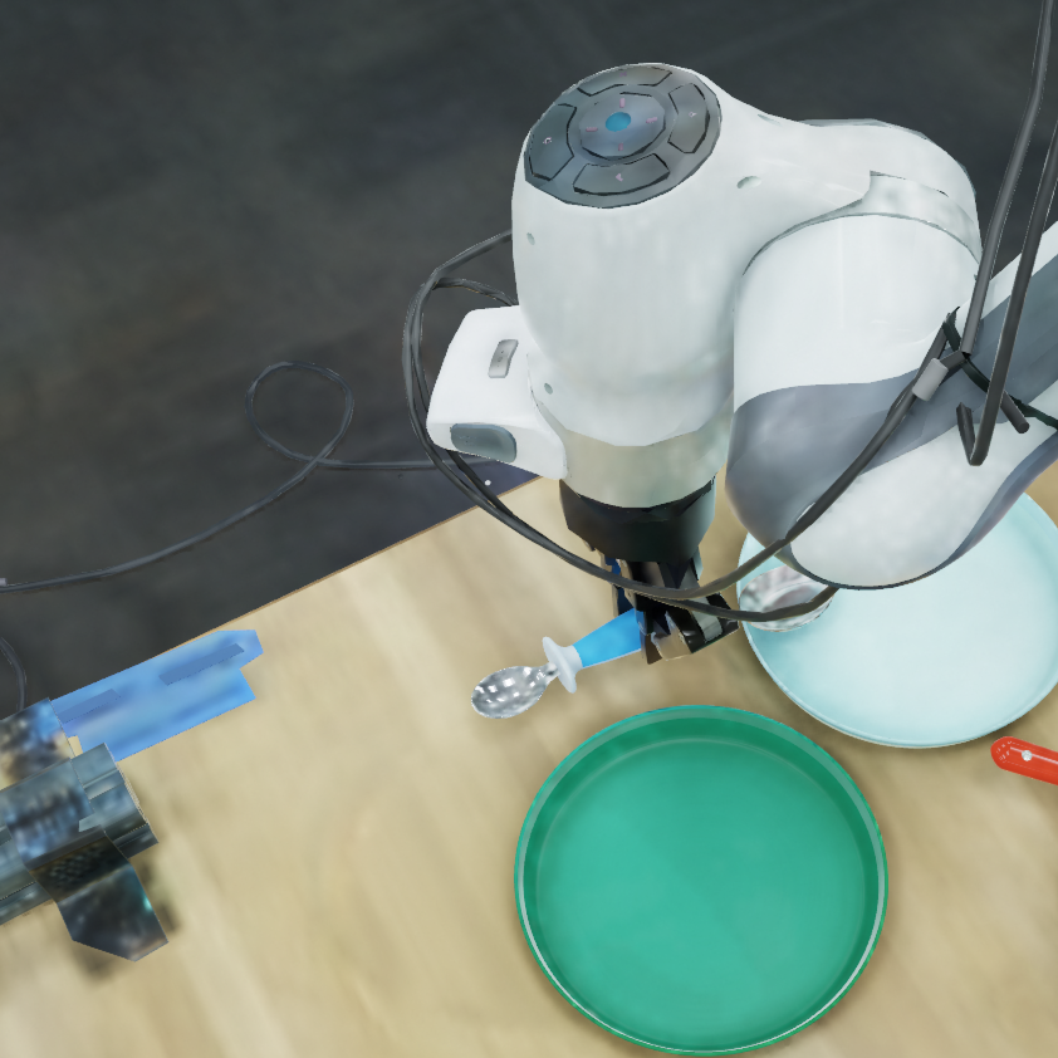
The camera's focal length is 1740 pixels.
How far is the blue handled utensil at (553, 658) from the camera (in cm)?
91.7
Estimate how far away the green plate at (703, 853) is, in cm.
86.5
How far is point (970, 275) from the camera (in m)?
0.630
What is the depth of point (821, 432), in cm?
58.1
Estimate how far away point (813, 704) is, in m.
0.921
